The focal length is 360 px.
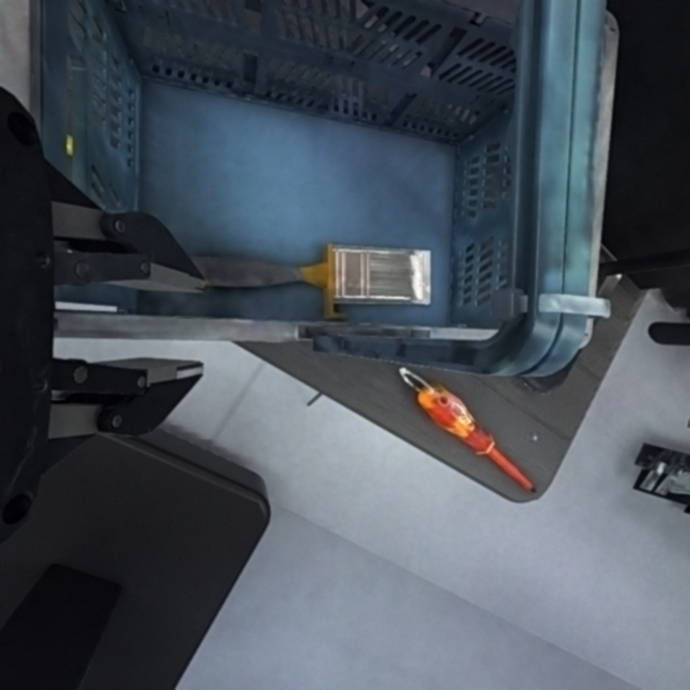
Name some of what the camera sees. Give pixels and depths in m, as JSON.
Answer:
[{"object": "paintbrush", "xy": [340, 271], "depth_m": 0.311}, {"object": "blue basket", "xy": [254, 202], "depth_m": 0.302}]

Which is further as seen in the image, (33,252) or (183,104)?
(183,104)

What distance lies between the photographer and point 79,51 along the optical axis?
6.75 inches

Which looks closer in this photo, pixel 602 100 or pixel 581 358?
pixel 602 100

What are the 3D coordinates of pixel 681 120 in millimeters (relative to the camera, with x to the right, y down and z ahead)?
(249, -166, 267)

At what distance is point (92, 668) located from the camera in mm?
747

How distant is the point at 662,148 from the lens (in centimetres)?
29.0

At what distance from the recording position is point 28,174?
65 mm

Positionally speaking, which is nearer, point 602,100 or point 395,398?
point 602,100

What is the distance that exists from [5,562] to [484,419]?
0.925 meters

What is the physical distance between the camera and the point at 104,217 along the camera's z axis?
102 mm

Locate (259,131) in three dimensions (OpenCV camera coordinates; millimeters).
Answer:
(-72, -178, 300)

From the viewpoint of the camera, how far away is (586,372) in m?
0.423

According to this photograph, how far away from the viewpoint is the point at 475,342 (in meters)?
0.087

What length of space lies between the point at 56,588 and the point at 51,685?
0.183 metres

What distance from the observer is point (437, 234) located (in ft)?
1.156

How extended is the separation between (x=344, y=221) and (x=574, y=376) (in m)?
0.320

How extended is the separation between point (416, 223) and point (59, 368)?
318 mm
